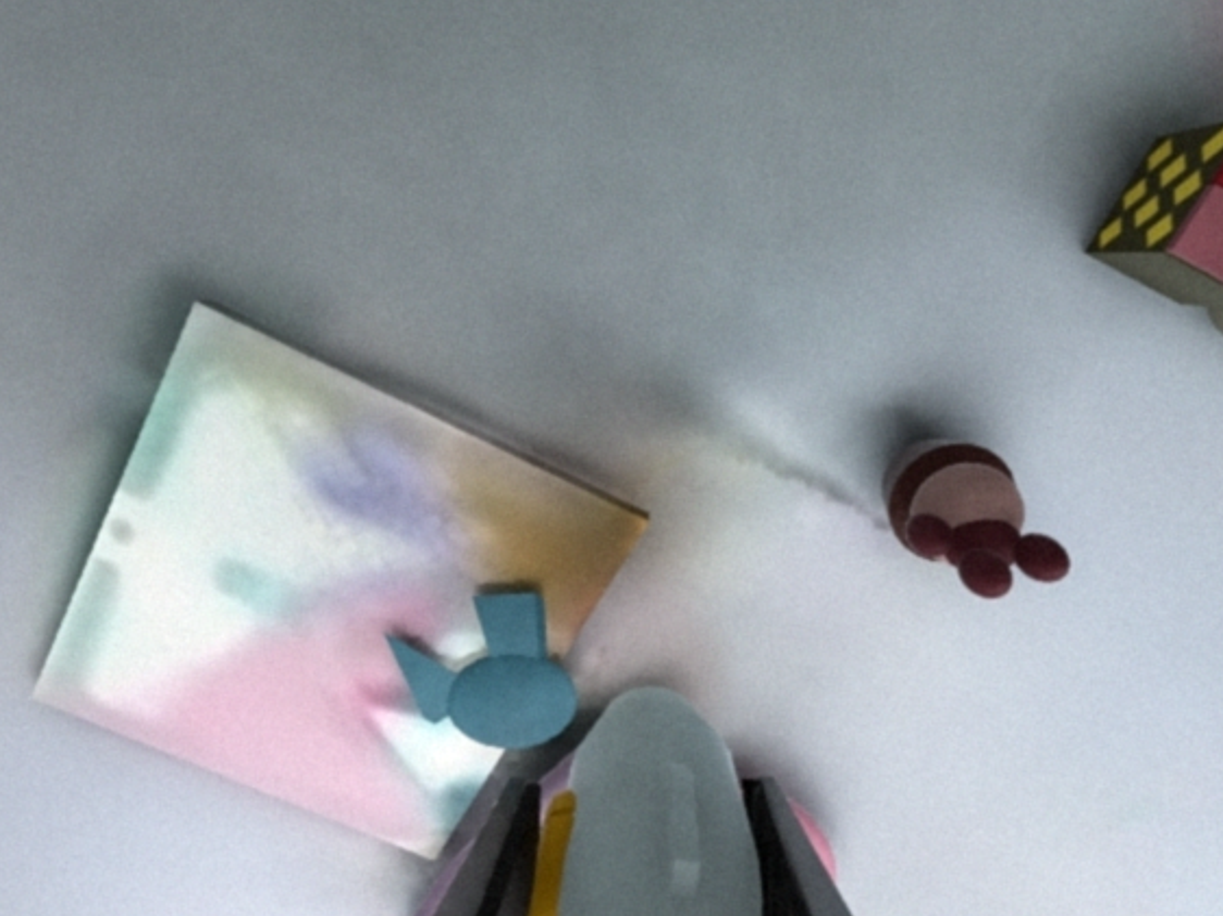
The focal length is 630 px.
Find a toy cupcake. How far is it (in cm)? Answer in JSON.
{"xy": [973, 531], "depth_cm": 14.1}
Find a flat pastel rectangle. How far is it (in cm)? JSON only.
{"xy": [227, 671], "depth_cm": 18.1}
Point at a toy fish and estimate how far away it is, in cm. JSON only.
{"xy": [525, 682], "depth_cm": 17.6}
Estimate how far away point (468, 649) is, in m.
0.179
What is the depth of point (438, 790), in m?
0.191
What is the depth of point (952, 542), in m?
0.143
